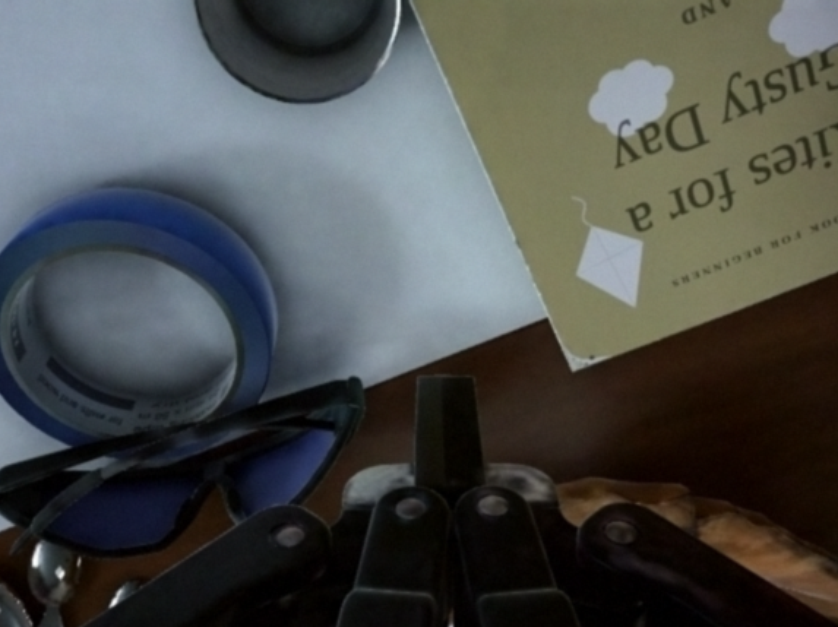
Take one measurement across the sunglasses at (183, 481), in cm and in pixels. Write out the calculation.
Actual size ≈ 12.4 cm
Opposite edges: (14, 525), (352, 439)
Size in pixels = √((352 - 14)² + (525 - 439)²) = 349 px
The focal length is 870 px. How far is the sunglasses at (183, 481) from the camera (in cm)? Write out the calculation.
Distance = focal length × actual size / size in pixels = 870 × 12.4 / 349 = 30.9 cm
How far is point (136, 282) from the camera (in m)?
0.296
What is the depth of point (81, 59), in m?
0.257
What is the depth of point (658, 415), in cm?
33.7
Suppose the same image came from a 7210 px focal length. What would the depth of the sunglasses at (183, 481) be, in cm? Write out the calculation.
Distance = focal length × actual size / size in pixels = 7210 × 12.4 / 349 = 256.2 cm
